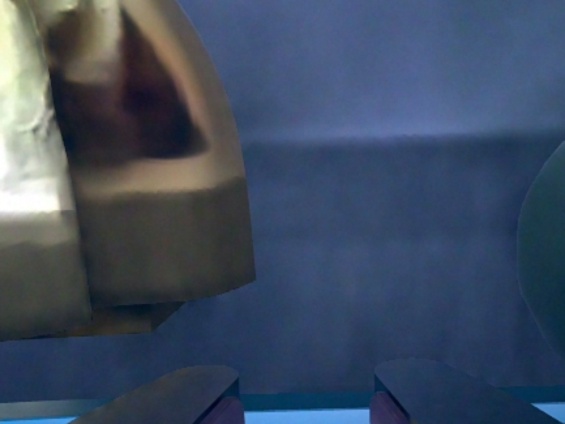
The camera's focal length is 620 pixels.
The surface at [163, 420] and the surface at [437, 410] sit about 6.1 centimetres from each other.
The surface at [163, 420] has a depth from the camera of 14.0 centimetres.
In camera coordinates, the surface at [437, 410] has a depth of 13.7 centimetres.
